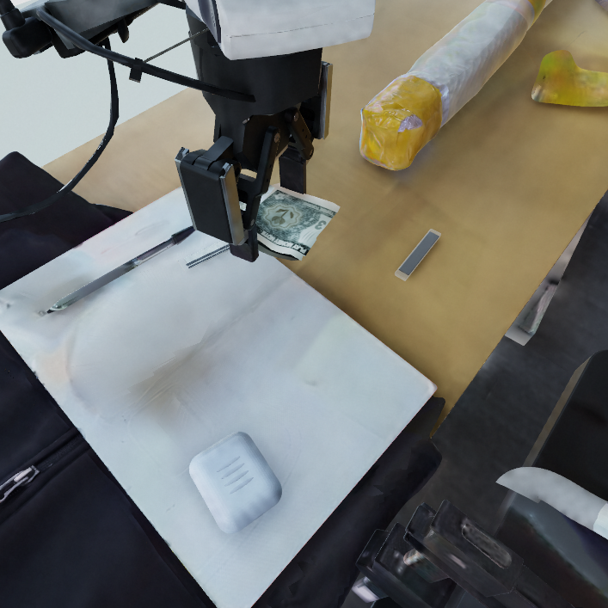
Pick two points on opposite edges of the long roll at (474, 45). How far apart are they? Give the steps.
Physical span ~ 7.5 cm
Edges: (454, 26), (498, 67)
Span in pixels = sqrt((498 - 454)**2 + (67 - 26)**2) = 60 px
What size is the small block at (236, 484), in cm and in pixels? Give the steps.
Physical span ~ 5.1 cm
Edges: (211, 445), (257, 517)
Span in pixels = sqrt((257 - 211)**2 + (517 - 445)**2) = 85 px
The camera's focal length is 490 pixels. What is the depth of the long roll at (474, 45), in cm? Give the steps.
Depth = focal length * physical span / span in pixels = 490 * 7.5 / 60 = 61.2 cm
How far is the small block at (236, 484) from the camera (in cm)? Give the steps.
Depth = focal length * physical span / span in pixels = 490 * 5.1 / 85 = 29.4 cm
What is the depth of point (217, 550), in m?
0.289
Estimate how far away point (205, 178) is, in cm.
27.0
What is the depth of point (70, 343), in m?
0.367
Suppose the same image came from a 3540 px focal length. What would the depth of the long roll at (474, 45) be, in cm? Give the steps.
Depth = focal length * physical span / span in pixels = 3540 * 7.5 / 60 = 442.5 cm
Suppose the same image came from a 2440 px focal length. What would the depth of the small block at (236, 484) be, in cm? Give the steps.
Depth = focal length * physical span / span in pixels = 2440 * 5.1 / 85 = 146.4 cm
